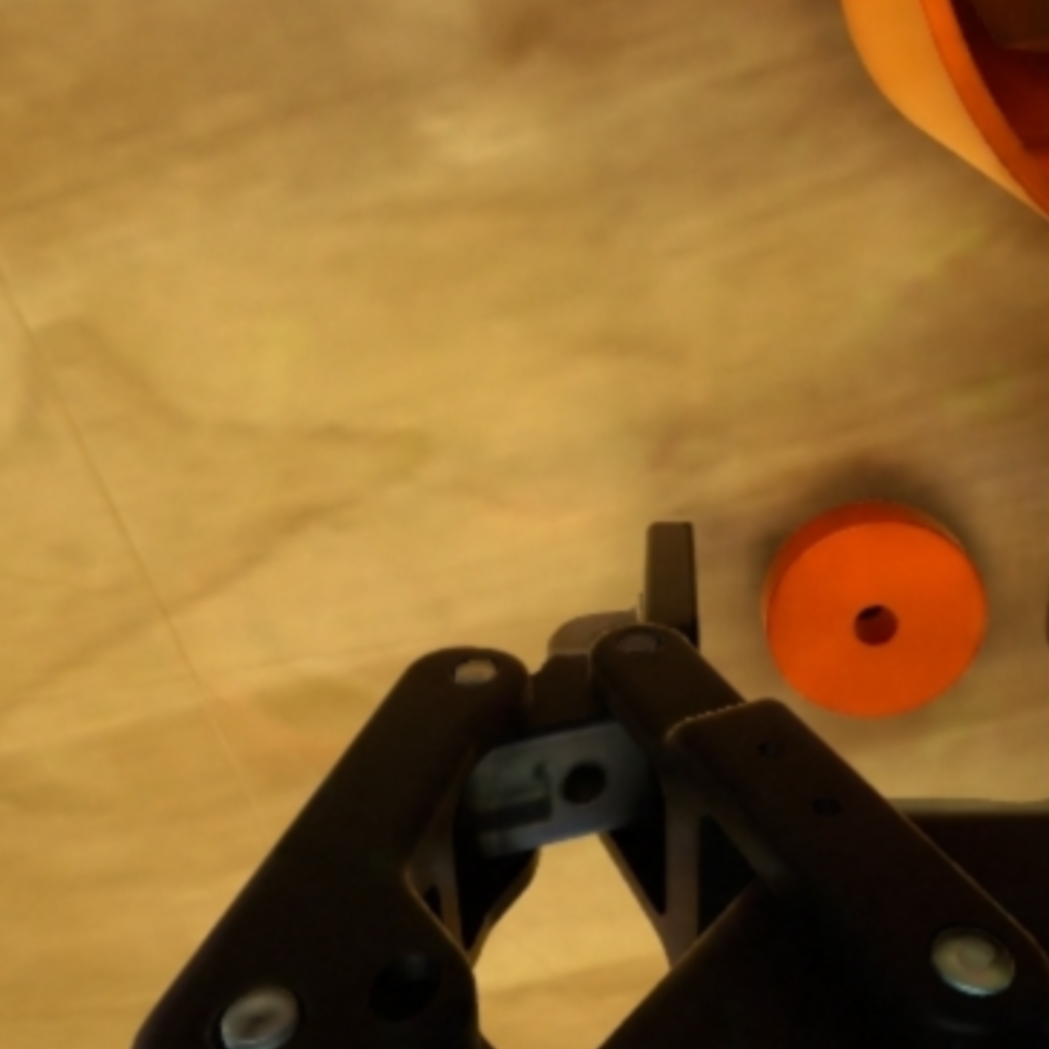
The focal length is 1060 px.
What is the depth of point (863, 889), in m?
0.079
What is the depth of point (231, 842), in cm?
20.3
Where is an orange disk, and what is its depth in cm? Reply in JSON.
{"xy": [949, 603], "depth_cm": 17.5}
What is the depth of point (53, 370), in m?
0.171
